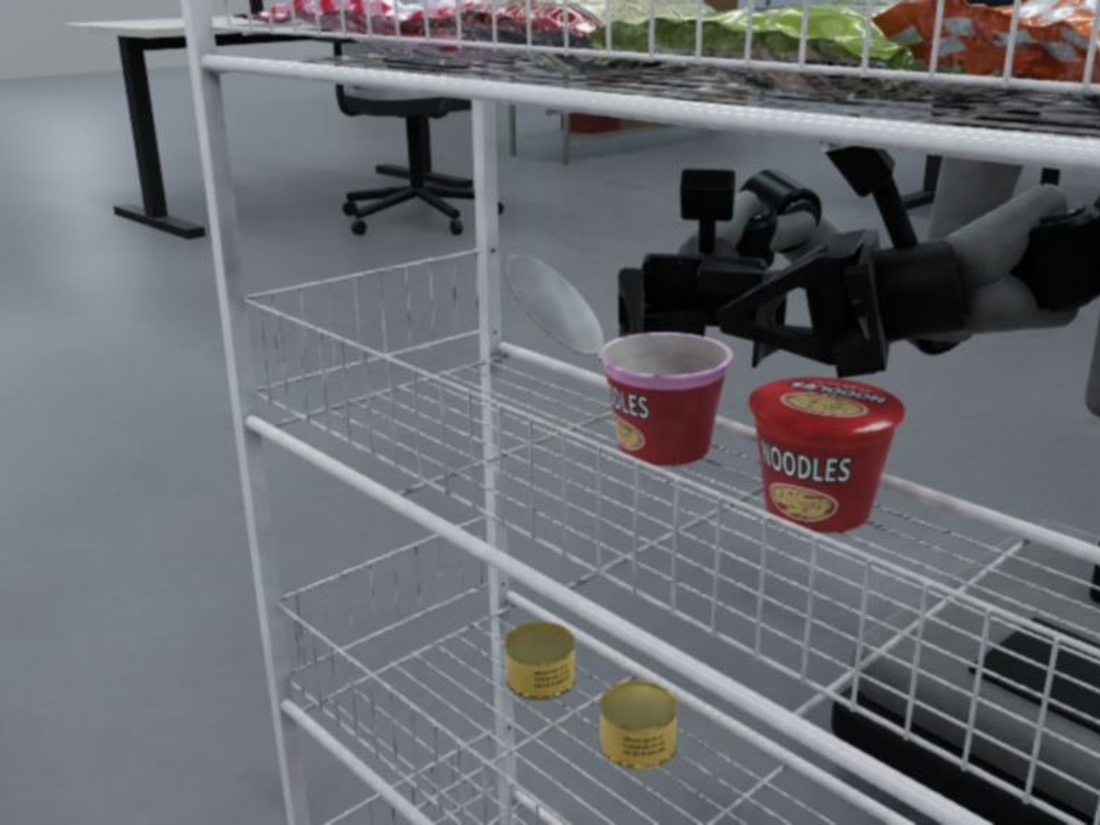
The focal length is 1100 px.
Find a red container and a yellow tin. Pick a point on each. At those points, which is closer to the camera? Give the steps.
Red container: pixel (814, 473), depth ~ 65.6 cm
Yellow tin: pixel (626, 718), depth ~ 87.5 cm
Comparison: 65.6 < 87.5
Closer: red container
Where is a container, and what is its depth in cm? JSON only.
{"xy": [655, 400], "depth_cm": 74.3}
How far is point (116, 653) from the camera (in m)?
1.59
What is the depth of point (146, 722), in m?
1.45
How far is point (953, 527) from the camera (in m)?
1.91
